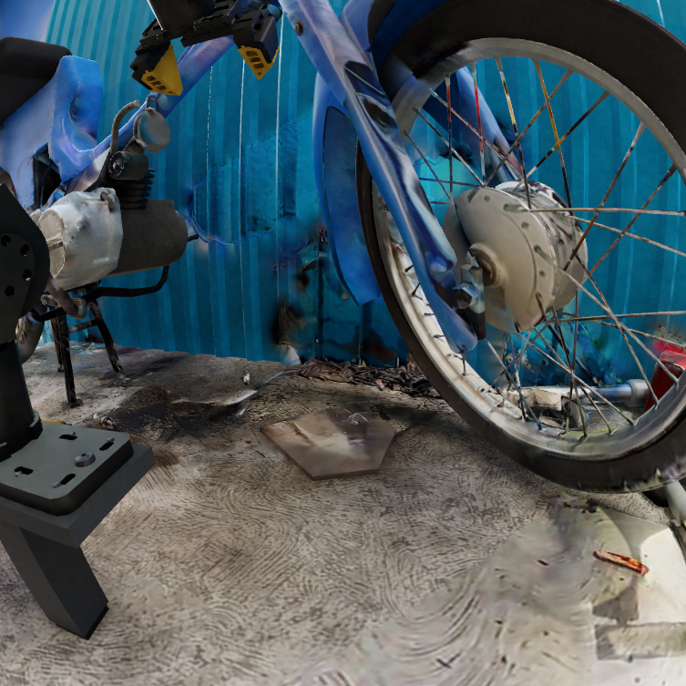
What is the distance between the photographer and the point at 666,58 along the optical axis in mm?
137

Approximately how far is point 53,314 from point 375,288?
569mm

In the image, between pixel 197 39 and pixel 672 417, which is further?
pixel 197 39

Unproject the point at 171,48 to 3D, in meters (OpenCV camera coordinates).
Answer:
(-0.193, -0.335, 0.337)

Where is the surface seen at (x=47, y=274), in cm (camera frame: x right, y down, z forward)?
(-17.2, -4.4, 18.7)

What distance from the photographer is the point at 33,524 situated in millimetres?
137

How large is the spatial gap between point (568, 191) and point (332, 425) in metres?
0.43

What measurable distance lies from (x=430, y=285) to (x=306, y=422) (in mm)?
307

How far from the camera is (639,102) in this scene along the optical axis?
170 millimetres

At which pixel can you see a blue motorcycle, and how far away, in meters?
[393,67], 0.348 meters

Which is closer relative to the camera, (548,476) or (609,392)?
(548,476)

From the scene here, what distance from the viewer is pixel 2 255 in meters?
0.15

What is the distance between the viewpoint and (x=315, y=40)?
1.092 feet

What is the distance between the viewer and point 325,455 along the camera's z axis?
0.48 m

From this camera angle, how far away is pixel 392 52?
0.34 m

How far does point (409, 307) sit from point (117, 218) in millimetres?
458

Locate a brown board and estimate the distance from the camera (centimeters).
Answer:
(343,450), 49.6 centimeters

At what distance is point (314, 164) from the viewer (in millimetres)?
538

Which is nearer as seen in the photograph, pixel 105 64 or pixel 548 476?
pixel 548 476
